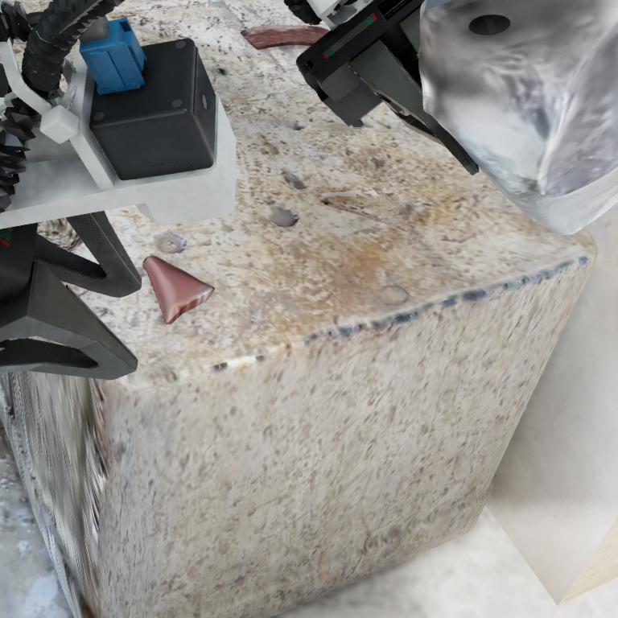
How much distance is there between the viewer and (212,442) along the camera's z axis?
675 mm

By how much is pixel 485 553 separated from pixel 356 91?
63.8 centimetres

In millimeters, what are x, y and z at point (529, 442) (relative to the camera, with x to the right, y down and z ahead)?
(221, 134, 963)

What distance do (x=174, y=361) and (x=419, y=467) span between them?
1.075 feet

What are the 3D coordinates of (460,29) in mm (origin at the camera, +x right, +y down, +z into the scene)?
(59, -108, 372)

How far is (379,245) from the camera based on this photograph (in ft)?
2.393

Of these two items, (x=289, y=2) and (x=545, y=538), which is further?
(x=545, y=538)

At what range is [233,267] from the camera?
2.253 ft

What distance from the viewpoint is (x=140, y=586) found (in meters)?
0.764

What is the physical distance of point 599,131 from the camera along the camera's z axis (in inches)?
17.38

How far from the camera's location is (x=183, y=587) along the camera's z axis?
0.799 m

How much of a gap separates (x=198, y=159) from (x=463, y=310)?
18.57 inches

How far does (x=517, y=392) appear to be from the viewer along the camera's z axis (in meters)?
0.854

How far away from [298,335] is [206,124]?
38.5 cm

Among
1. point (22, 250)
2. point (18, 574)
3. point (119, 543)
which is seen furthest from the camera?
point (18, 574)

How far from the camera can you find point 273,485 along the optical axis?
75.5 centimetres

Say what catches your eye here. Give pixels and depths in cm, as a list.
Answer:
- dark red curved strip [284,32]: 92.8 cm
- reddish triangular wedge [172,280]: 65.7 cm

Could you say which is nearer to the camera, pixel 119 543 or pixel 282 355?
pixel 282 355
